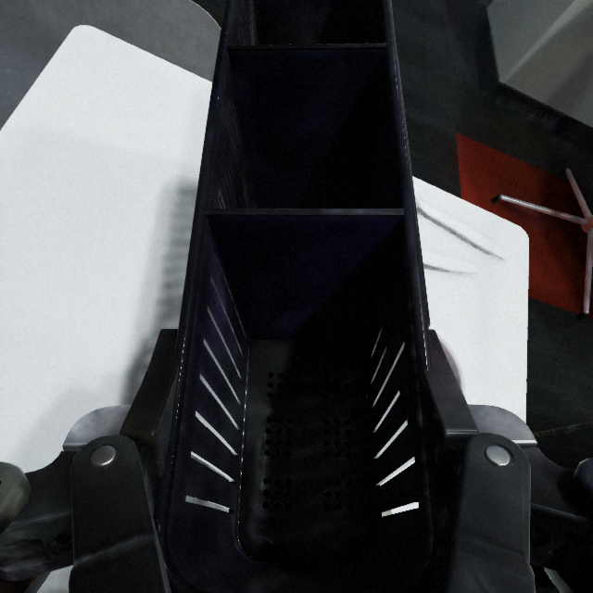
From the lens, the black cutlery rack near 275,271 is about 162 millimetres away.
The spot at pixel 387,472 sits 153 millimetres from the camera.
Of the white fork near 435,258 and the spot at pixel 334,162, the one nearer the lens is the spot at pixel 334,162.
